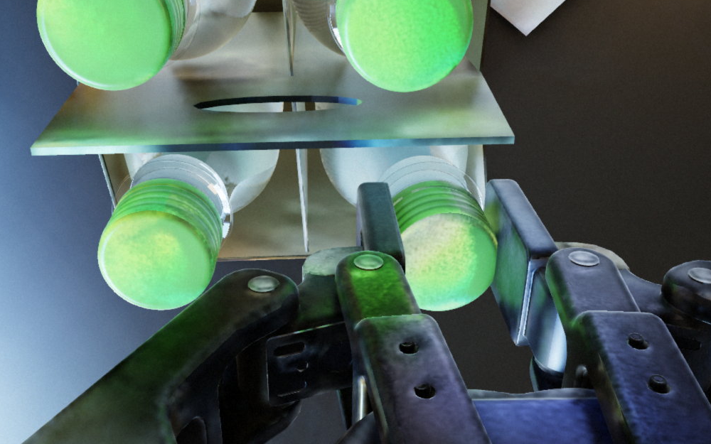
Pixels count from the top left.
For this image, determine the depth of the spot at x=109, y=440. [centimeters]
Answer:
8.6
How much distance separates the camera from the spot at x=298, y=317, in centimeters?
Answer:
12.0
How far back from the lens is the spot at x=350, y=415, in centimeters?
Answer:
12.4
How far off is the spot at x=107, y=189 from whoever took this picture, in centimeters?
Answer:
32.4
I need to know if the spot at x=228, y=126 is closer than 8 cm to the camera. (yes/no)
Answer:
no
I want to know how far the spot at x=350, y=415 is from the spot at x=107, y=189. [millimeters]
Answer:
234
